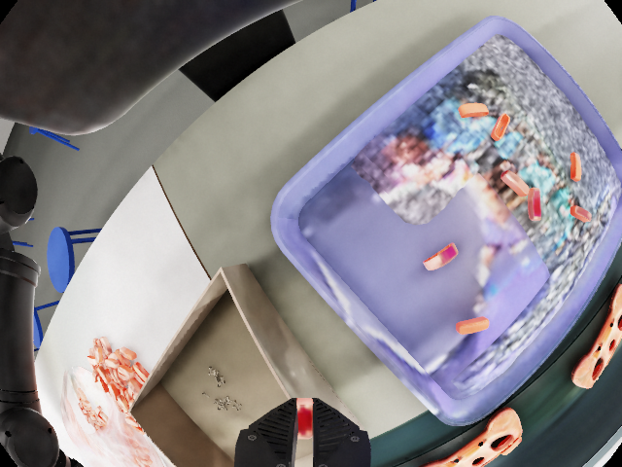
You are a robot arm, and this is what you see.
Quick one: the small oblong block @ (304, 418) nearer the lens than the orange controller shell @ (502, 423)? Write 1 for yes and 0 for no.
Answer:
1
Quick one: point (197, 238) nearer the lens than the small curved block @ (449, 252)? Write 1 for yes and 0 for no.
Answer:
0
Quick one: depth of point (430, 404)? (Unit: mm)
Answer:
189
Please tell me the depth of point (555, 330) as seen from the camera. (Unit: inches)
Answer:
6.8
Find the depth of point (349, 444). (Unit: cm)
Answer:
9.9
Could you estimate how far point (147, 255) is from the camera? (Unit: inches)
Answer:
11.3
